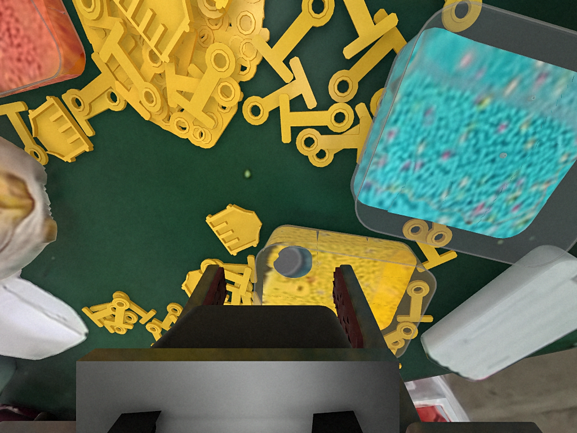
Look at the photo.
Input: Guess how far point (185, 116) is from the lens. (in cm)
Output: 19 centimeters, roughly.
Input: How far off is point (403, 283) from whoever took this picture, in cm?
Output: 22 centimeters.
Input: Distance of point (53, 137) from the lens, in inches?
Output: It's about 9 inches away.
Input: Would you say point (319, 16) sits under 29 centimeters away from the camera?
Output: Yes.
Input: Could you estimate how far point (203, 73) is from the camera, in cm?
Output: 17 centimeters or so.
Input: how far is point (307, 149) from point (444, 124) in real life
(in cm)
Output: Around 9 centimeters.
